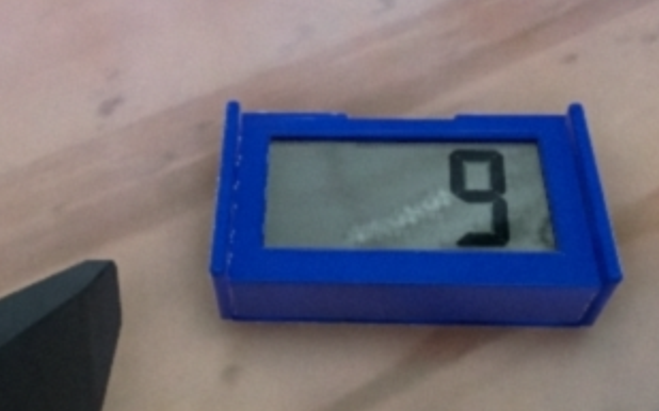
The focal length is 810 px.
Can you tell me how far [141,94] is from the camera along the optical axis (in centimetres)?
16.2

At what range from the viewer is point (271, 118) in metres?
0.139

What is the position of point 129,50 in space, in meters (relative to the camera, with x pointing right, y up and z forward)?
(-0.043, 0.033, 0.168)

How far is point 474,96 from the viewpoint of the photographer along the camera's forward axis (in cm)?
16.2

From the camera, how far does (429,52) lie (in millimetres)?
169

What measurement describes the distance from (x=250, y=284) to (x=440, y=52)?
7.3 cm

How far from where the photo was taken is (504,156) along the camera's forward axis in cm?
13.8

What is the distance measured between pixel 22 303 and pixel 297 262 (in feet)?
0.149

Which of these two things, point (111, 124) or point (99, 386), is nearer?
point (99, 386)

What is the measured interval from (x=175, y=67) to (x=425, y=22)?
2.14 inches

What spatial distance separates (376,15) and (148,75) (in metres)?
0.051

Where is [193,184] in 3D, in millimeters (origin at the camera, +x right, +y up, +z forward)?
(-26, 4, 150)

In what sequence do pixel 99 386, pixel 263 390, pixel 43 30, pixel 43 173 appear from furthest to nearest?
pixel 43 30 > pixel 43 173 > pixel 263 390 > pixel 99 386

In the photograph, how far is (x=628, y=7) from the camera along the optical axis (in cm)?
17.7

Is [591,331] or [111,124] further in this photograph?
[111,124]

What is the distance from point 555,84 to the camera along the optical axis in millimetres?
164

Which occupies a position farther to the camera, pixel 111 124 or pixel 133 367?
pixel 111 124

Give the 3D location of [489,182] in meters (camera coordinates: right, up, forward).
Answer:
(0.026, 0.004, 0.135)

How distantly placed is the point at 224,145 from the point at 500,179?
0.046 metres

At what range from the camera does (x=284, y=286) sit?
0.123 meters

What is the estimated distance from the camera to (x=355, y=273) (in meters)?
0.123

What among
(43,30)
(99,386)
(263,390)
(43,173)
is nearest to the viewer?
(99,386)

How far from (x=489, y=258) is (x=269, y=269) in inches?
1.32
